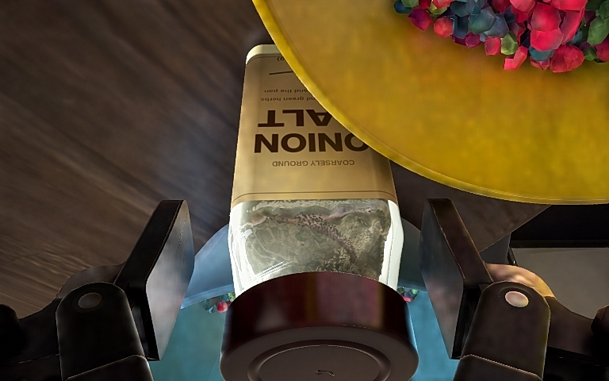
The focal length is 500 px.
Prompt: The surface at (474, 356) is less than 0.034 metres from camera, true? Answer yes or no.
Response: no

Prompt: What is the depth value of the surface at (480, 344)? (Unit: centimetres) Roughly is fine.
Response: Roughly 8 centimetres from the viewpoint.

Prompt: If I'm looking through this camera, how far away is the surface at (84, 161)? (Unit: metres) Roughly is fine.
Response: Approximately 0.21 metres.

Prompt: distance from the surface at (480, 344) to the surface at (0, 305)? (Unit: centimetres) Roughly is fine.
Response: Approximately 8 centimetres.

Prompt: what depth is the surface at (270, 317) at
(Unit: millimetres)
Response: Close to 98 millimetres.

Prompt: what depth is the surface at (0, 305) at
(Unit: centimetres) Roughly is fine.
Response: The camera is 9 centimetres from the surface at (0, 305).

